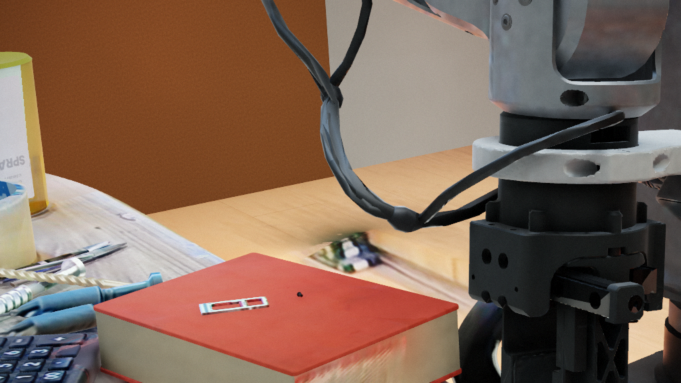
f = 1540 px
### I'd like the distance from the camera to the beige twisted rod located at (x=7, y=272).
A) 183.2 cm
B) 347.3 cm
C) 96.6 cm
C

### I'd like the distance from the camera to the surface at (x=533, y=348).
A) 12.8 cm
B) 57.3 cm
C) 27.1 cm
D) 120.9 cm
B

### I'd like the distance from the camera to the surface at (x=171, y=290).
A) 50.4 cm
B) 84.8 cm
B

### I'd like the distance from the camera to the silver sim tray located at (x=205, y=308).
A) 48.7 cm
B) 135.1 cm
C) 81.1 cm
C

